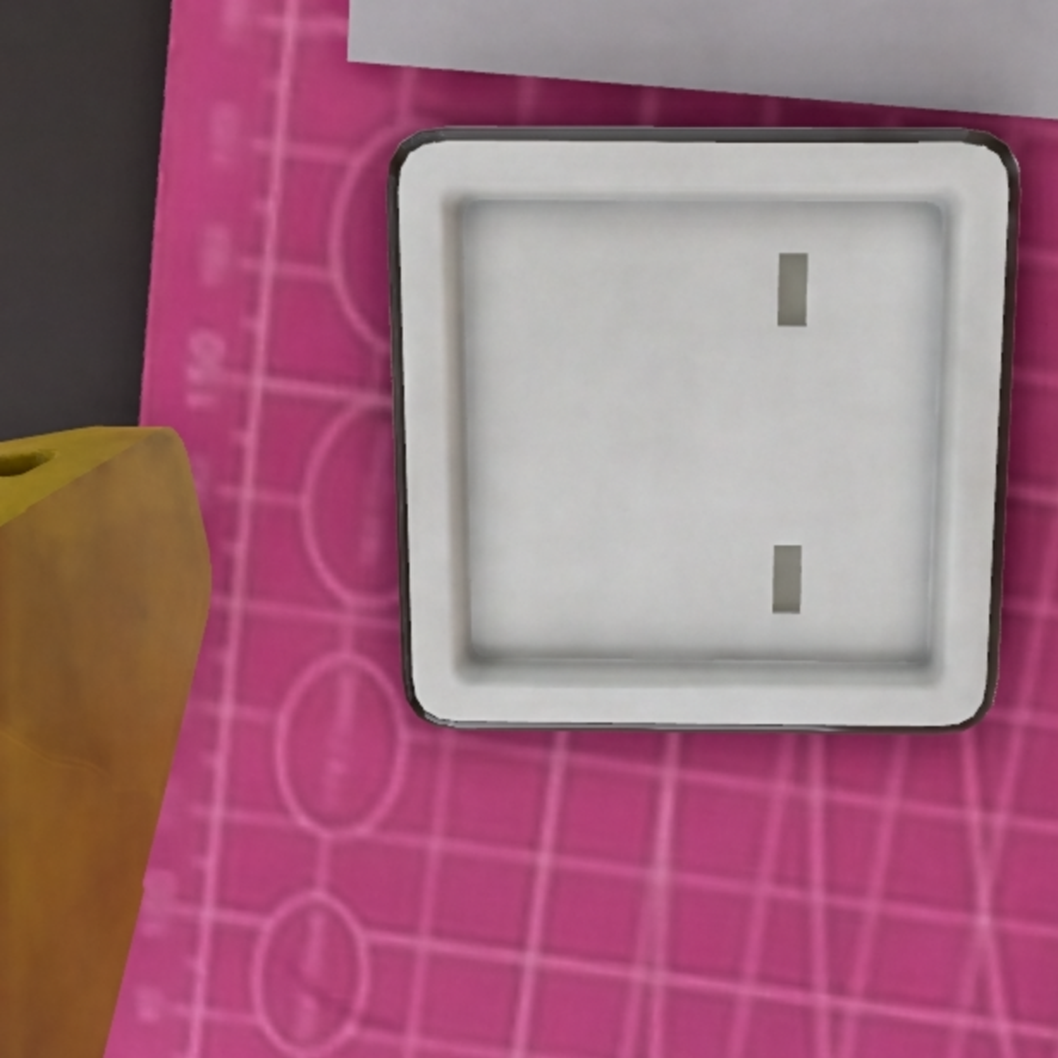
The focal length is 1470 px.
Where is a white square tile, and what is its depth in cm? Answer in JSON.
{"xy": [683, 523], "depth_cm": 12.4}
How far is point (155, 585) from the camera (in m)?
0.092
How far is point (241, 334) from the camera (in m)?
0.125
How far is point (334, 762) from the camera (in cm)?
13.2
